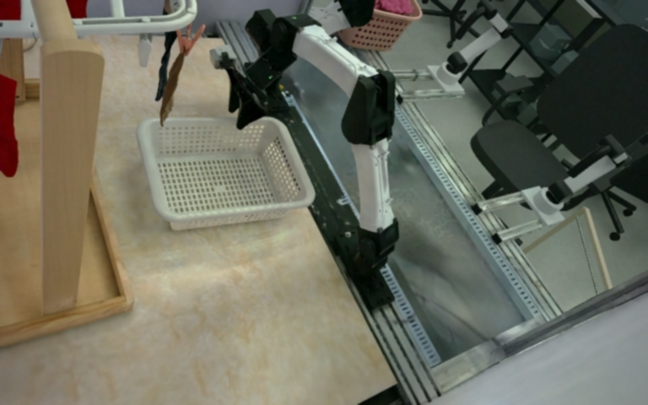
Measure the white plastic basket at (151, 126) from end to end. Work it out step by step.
Physical size ≈ 35.0 cm
Edges: (145, 176), (300, 157)
Size in pixels = √((300 − 145)² + (176 − 157)²) = 156 px
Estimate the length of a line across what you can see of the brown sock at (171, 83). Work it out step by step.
Physical size ≈ 10.6 cm
Edges: (161, 126), (178, 54)
Size in pixels = √((178 − 161)² + (126 − 54)²) = 74 px
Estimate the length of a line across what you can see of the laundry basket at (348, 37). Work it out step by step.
Physical size ≈ 27.8 cm
Edges: (353, 47), (419, 6)
Size in pixels = √((419 − 353)² + (47 − 6)²) = 78 px
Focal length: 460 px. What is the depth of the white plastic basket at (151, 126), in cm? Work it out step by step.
Distance from the camera = focal length × physical size / size in pixels = 460 × 35.0 / 156 = 103.2 cm
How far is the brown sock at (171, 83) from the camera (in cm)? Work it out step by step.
Distance from the camera = focal length × physical size / size in pixels = 460 × 10.6 / 74 = 65.9 cm
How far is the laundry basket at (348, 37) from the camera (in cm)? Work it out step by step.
Distance from the camera = focal length × physical size / size in pixels = 460 × 27.8 / 78 = 163.9 cm
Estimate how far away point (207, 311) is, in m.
0.907
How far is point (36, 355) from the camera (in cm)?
75.7
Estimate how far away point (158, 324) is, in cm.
85.8
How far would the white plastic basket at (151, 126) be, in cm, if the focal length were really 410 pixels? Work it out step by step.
Distance from the camera = focal length × physical size / size in pixels = 410 × 35.0 / 156 = 92.0 cm
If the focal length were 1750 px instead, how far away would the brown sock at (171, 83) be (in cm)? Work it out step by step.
Distance from the camera = focal length × physical size / size in pixels = 1750 × 10.6 / 74 = 250.7 cm
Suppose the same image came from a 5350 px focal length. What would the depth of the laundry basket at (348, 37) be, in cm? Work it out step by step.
Distance from the camera = focal length × physical size / size in pixels = 5350 × 27.8 / 78 = 1906.8 cm
